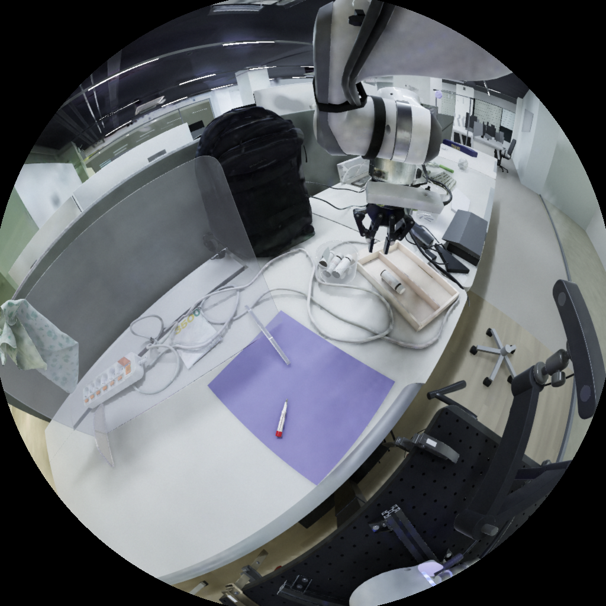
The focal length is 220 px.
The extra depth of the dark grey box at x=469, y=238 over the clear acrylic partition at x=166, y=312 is 24.0 cm.
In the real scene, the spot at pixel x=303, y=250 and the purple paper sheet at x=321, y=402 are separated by 45.2 cm, point to point.
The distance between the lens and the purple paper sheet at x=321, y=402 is 39.3 cm.
